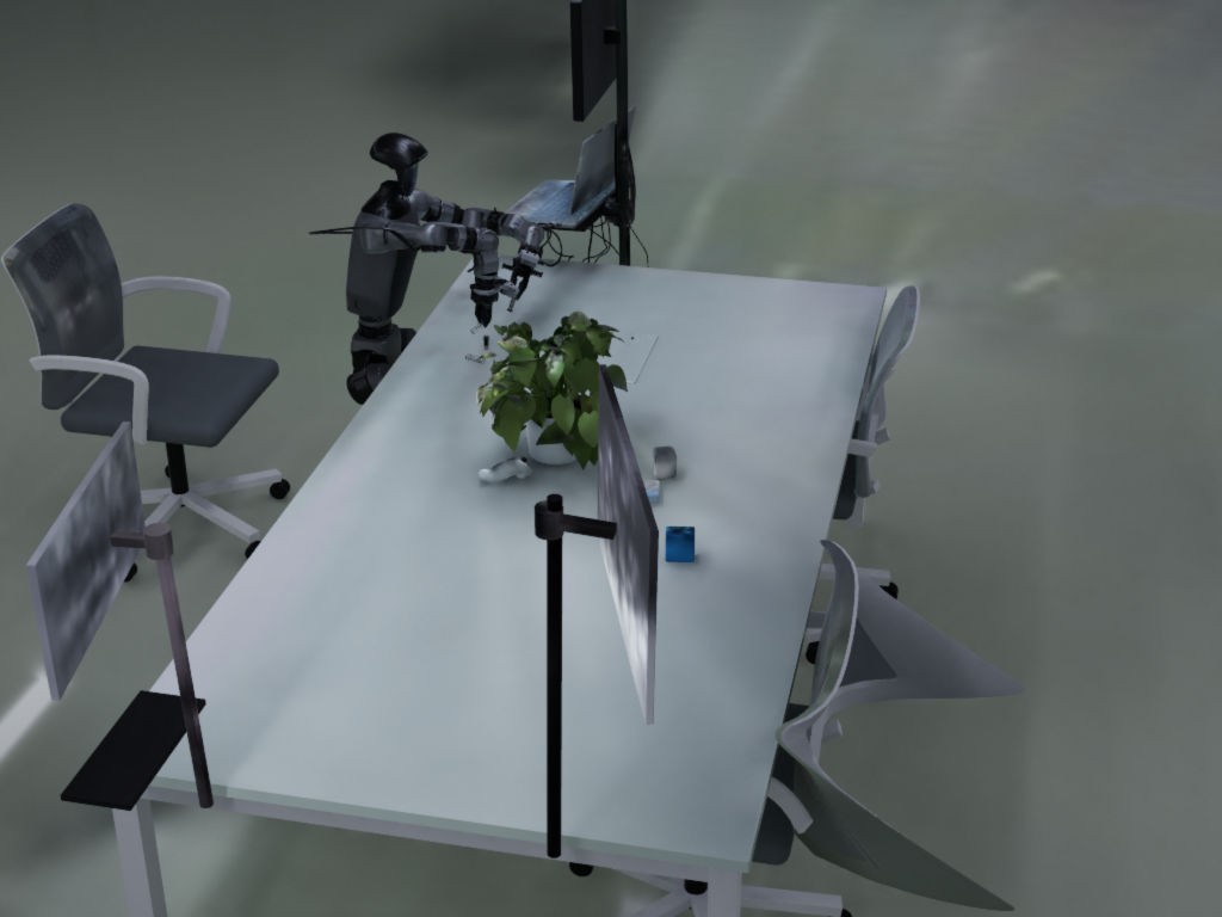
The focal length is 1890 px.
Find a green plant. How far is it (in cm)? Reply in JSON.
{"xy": [566, 429], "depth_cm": 420.5}
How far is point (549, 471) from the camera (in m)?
4.348
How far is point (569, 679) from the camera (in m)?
3.622
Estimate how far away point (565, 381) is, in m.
4.432
